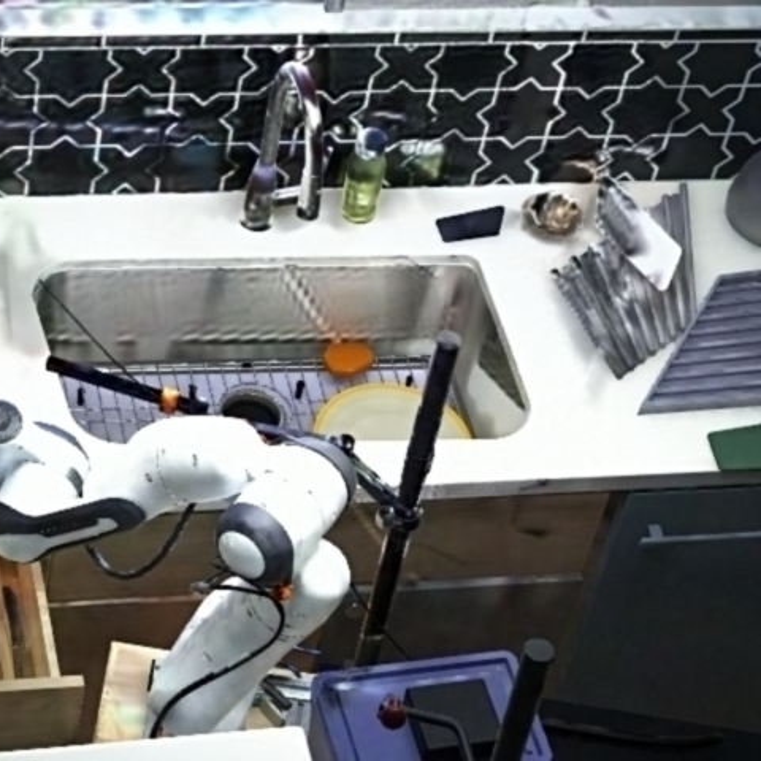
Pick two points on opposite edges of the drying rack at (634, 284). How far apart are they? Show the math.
Physical size ≈ 24.5 cm
Edge pixels: (553, 281), (694, 270)
Size in the image = sqrt((694 - 553)^2 + (281 - 270)^2) = 141 px
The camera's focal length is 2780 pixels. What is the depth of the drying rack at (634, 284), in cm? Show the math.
Depth = focal length * physical size / size in the image = 2780 * 24.5 / 141 = 483.0 cm
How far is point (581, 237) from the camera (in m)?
4.62
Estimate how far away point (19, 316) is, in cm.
431.6
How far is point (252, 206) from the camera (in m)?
4.50
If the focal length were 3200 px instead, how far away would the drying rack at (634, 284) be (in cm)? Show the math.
Depth = focal length * physical size / size in the image = 3200 * 24.5 / 141 = 556.0 cm
